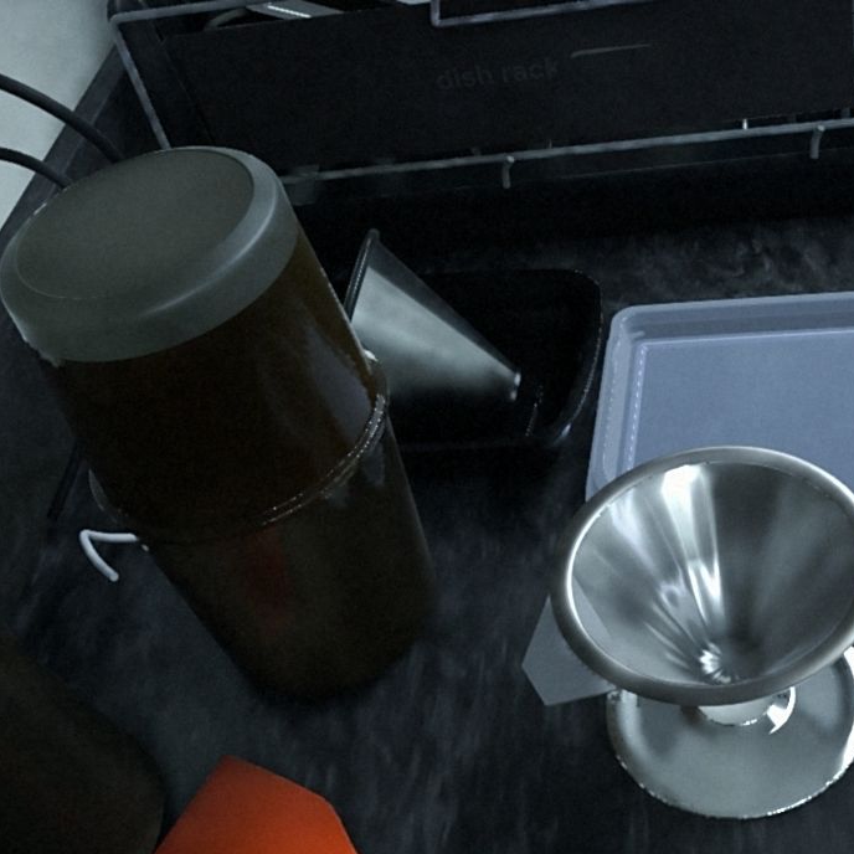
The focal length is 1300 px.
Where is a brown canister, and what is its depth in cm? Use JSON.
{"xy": [152, 329], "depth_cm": 40.0}
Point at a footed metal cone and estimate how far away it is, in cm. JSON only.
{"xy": [770, 569], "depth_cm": 47.7}
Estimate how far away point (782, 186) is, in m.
0.688
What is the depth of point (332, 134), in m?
0.680
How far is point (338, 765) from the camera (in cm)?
51.7
